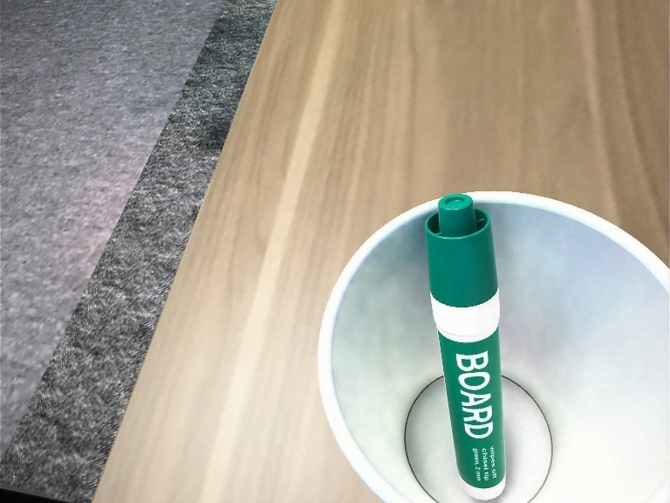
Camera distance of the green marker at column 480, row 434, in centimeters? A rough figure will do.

17cm.

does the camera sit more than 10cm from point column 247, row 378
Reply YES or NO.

YES.

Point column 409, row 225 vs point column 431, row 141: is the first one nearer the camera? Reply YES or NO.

YES.

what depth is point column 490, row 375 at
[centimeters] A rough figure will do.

15cm.

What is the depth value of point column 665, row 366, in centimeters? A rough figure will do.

12cm.

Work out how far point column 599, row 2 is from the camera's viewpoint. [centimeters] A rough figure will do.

34cm.

